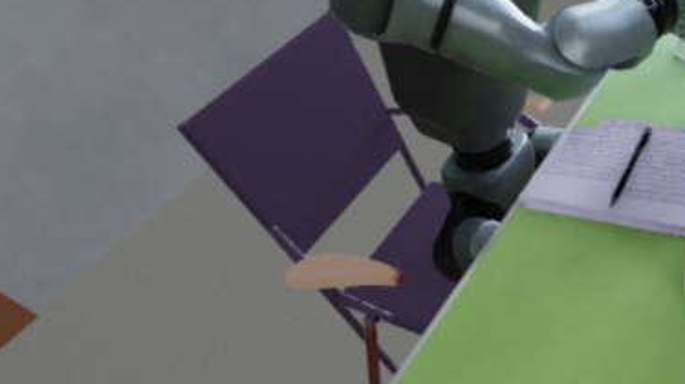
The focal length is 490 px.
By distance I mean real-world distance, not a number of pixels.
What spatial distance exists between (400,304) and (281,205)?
30.9cm

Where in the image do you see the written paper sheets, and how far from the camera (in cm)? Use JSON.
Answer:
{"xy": [592, 183], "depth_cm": 56.2}

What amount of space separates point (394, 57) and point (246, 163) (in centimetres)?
49.1

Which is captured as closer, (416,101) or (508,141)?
(416,101)

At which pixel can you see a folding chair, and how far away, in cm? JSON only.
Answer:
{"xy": [295, 156], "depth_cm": 105.1}

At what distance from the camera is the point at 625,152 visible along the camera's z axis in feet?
1.876

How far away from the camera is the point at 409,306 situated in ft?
3.294

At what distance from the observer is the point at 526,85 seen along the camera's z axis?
1.357 ft

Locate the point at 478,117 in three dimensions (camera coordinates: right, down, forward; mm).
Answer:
(160, -89, 572)

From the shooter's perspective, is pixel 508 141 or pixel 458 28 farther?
pixel 508 141

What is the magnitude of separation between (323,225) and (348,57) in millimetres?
363

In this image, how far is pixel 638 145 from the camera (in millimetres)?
557

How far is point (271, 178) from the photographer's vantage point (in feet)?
3.357

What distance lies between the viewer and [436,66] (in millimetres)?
520

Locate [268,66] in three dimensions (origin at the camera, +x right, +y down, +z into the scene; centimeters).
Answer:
(-12.4, -22.8, 99.0)

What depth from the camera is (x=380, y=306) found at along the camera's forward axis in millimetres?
1046

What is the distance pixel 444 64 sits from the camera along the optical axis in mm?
511

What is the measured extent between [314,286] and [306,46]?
19.14 inches

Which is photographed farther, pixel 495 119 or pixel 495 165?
pixel 495 165
